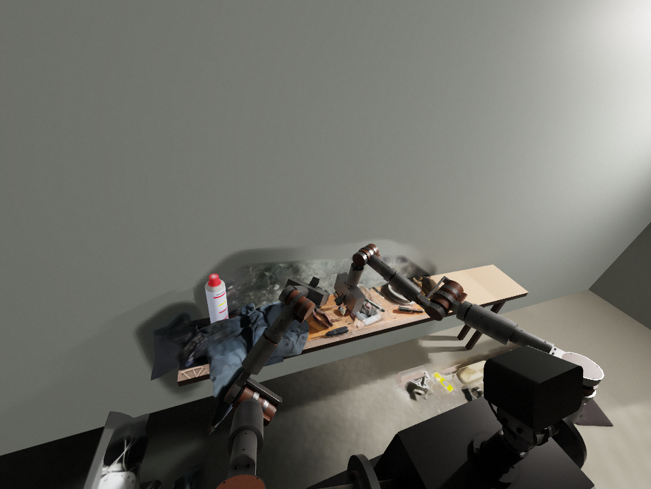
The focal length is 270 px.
<question>Estimate how far from the lens the white spray can at (219,312) is.
[1] 51 centimeters
[2] 99 centimeters</question>
<answer>2</answer>
<question>How far into the scene is the spot at (581,393), counting from the camera?
[1] 133 centimeters
[2] 88 centimeters
[3] 39 centimeters
[4] 58 centimeters</question>
<answer>3</answer>
<question>Okay, the dark grey rag at (180,345) versus the spot at (247,481): which one's closer to the camera?
[1] the spot at (247,481)
[2] the dark grey rag at (180,345)</question>
<answer>1</answer>
